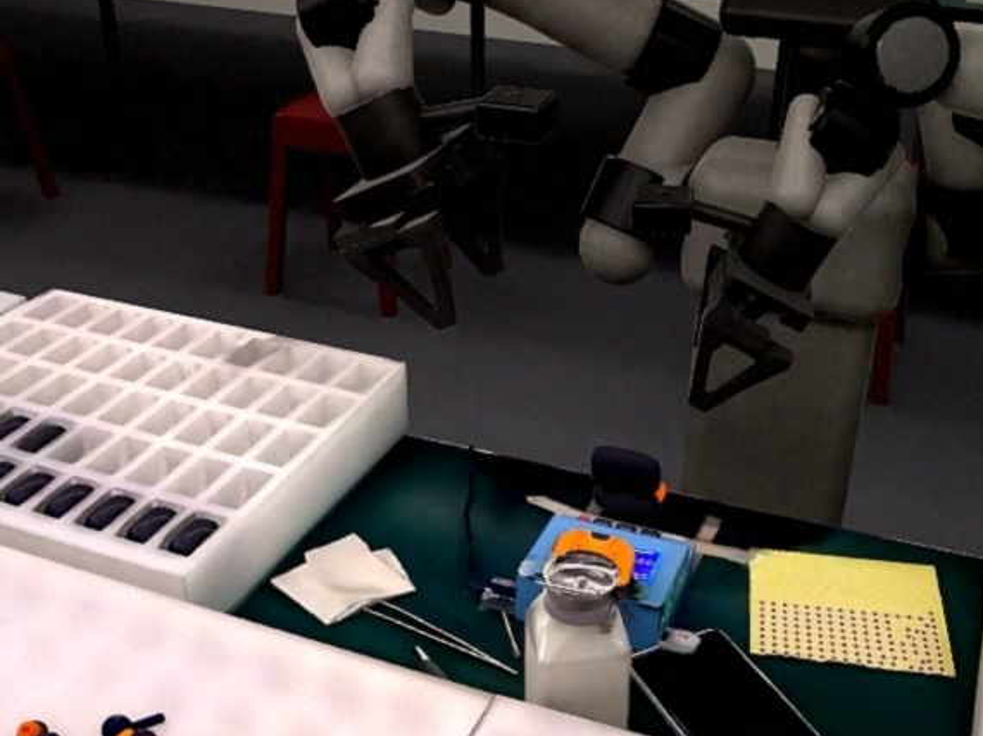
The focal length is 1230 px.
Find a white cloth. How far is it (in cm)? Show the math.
Position in the image: (335, 566)
Opposite edges: (291, 599), (396, 557)
Apparent size = √((396 - 291)² + (599 - 557)²) = 113 px
True size ≈ 8.6 cm
Distance from the camera = focal length · true size / apparent size = 1230 · 8.6 / 113 = 93.6 cm
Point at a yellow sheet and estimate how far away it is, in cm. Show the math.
Position in the image: (787, 597)
Opposite edges: (750, 601), (944, 621)
Apparent size = √((944 - 750)² + (621 - 601)²) = 195 px
True size ≈ 13.9 cm
Distance from the camera = focal length · true size / apparent size = 1230 · 13.9 / 195 = 87.7 cm
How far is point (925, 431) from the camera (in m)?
2.626
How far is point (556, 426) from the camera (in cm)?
260.7
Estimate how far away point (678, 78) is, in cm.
112.5
